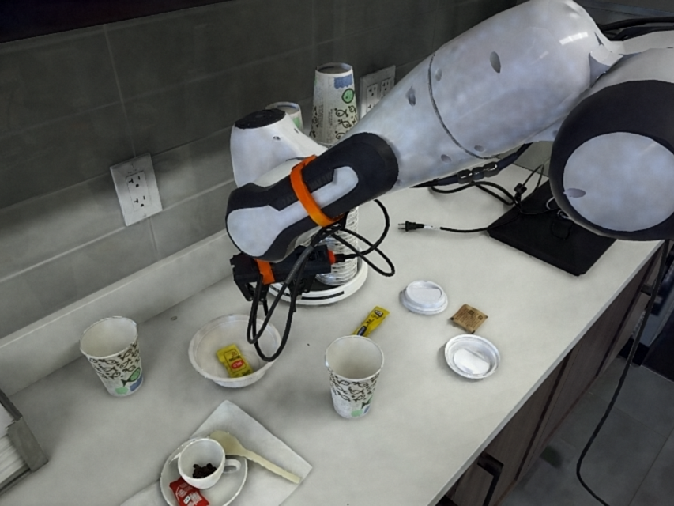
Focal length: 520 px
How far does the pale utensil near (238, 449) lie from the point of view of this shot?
757 mm
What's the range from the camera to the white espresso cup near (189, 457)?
732 mm
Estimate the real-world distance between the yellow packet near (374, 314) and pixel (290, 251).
432 mm
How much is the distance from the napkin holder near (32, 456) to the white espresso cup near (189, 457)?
225 mm
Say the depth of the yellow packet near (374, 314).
1011 mm
